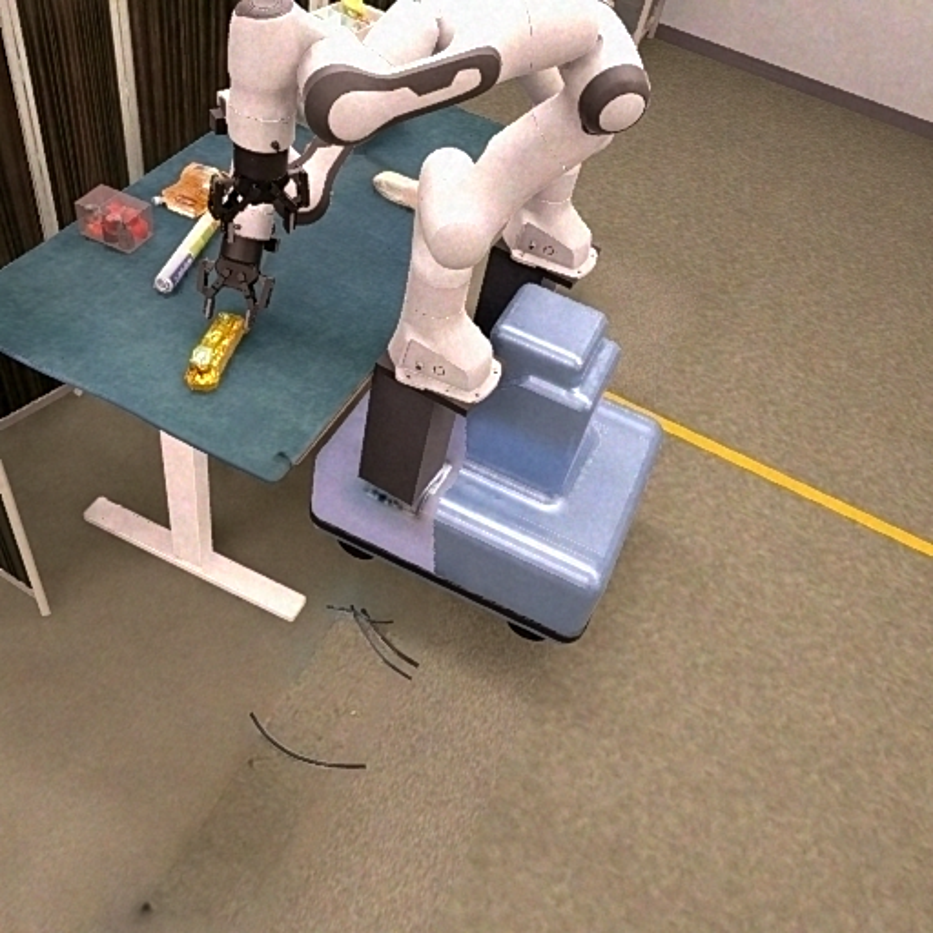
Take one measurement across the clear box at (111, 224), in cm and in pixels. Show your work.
Physical size: about 11.0 cm
Edges: (104, 243), (124, 193)
Size in pixels = sqrt((124 - 104)^2 + (243 - 193)^2) = 54 px
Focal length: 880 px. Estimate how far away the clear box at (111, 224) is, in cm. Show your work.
Distance from the camera = focal length * physical size / size in pixels = 880 * 11.0 / 54 = 179.3 cm
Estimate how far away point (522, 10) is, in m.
1.13
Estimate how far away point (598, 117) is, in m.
1.24
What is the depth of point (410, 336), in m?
1.61
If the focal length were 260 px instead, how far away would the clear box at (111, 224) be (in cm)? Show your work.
Distance from the camera = focal length * physical size / size in pixels = 260 * 11.0 / 54 = 53.0 cm
